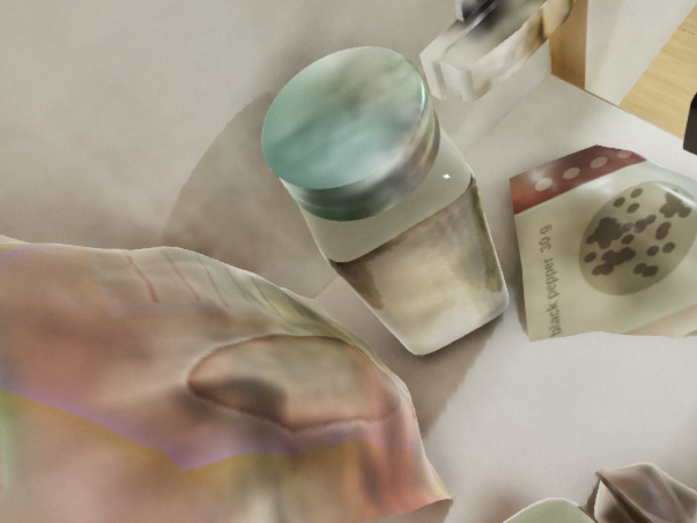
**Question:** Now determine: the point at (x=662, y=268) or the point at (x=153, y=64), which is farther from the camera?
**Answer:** The point at (x=662, y=268).

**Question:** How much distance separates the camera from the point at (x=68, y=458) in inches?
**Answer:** 2.8 inches.

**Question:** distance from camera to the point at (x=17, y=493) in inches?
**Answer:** 2.5 inches.

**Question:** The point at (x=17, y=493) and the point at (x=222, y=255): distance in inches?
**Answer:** 5.1 inches.

